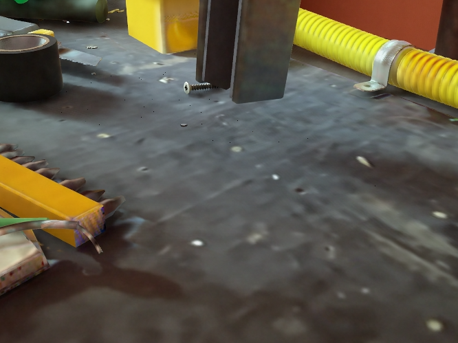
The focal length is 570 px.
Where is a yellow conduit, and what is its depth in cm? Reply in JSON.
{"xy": [333, 46], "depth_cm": 35.6}
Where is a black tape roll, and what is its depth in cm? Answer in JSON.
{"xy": [36, 56], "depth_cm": 30.5}
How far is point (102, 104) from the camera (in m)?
0.313
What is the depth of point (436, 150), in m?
0.266
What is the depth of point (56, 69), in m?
0.320
